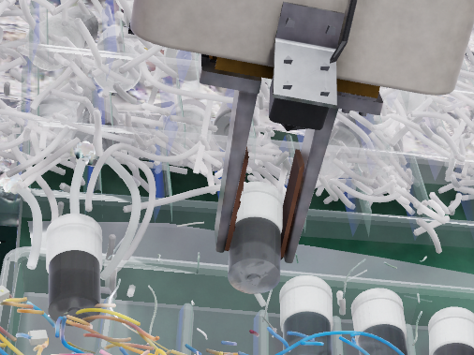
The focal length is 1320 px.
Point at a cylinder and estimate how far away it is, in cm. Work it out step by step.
Location: (261, 245)
Edge pixels: (252, 294), (259, 181)
Span in pixels = sqrt((259 - 252)^2 + (294 - 181)^2) = 113 px
Physical span ≈ 5.6 cm
Distance from the camera = focal length * physical span / span in pixels = 1320 * 5.6 / 113 = 65.4 cm
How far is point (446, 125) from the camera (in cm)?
84.4
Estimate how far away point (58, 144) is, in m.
0.672
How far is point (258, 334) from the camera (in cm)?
65.1
